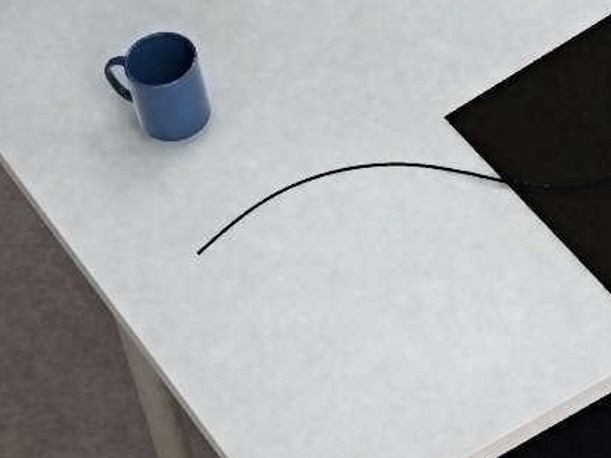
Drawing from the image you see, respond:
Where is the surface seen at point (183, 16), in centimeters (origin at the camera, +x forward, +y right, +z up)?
(476.2, -13.5, 23.5)

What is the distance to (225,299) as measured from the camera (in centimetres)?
449.2

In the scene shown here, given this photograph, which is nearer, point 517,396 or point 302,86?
point 517,396

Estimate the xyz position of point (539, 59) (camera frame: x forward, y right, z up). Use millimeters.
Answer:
(4632, 253, 183)

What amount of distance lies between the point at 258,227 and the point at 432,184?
190 mm

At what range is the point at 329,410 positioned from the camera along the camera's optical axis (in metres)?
4.376

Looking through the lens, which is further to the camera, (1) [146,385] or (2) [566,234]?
(1) [146,385]

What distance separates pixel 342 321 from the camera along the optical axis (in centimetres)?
444.7

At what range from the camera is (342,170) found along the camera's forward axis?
4.576m

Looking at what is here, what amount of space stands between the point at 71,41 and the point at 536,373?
72.9 centimetres

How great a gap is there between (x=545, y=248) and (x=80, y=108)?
569 millimetres

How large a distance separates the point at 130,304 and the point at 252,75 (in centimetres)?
33.0

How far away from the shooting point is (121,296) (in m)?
4.518

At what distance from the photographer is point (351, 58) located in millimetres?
4682

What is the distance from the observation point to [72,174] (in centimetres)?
463.9

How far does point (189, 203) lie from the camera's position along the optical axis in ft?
15.043
